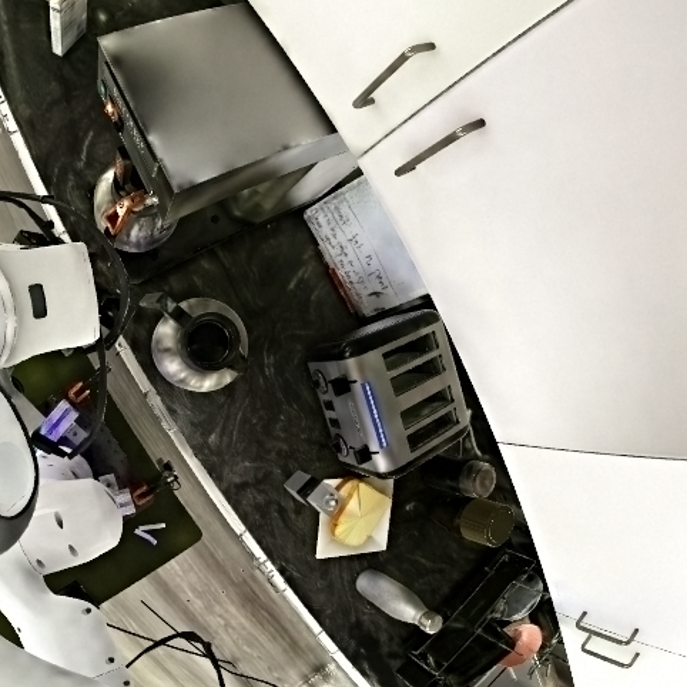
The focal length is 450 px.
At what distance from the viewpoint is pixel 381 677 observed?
39.31 inches

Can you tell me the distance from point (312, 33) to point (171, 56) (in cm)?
15.9

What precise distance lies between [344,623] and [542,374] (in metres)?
0.833

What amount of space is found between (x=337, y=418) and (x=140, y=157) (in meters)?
0.616

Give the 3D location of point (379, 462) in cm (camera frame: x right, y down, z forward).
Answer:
(7.0, 21.8, 81.4)

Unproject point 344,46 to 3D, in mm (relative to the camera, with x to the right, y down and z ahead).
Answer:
(12, -304, 397)

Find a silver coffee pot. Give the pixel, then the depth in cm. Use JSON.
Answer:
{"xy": [184, 345], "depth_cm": 66.3}

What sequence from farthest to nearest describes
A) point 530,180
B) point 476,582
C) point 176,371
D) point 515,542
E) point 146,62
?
1. point 515,542
2. point 476,582
3. point 176,371
4. point 146,62
5. point 530,180

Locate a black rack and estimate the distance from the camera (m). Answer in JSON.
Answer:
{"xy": [425, 682], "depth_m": 0.886}

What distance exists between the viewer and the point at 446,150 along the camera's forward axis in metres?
0.393

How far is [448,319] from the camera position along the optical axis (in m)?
0.527

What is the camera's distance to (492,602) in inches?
39.93

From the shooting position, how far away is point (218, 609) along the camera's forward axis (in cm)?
162.5

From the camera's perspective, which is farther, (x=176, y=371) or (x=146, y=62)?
(x=176, y=371)

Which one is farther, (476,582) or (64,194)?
(476,582)

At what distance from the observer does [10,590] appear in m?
0.356

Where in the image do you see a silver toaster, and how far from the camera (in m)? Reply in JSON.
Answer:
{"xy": [406, 394], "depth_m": 0.832}

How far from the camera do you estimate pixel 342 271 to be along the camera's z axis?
97.8 cm

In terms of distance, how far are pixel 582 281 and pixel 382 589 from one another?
2.600 ft

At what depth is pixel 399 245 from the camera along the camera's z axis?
886 millimetres
